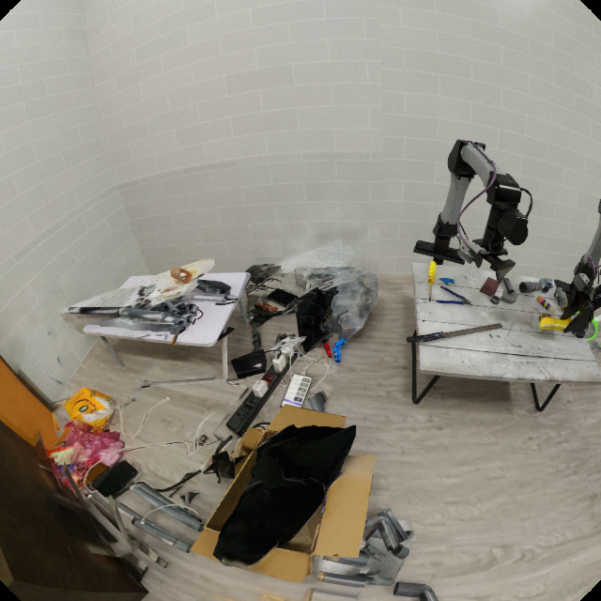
How far does the point at column 456, row 336 lie from the point of view of this shot?
[1] 26.6 in
[2] 58.9 in
[3] 39.6 in
Answer: [1] 26.6 in
Of the point at column 341, row 138 and the black bag seen at column 297, row 473, which lies nearer to the camera?
[1] the point at column 341, row 138
[2] the black bag seen at column 297, row 473
Answer: [2] the black bag seen at column 297, row 473
Along the viewing direction, how far away is the point at column 296, row 572?
[1] 17.1 in
[2] 11.9 in
Answer: [1] 17.1 in
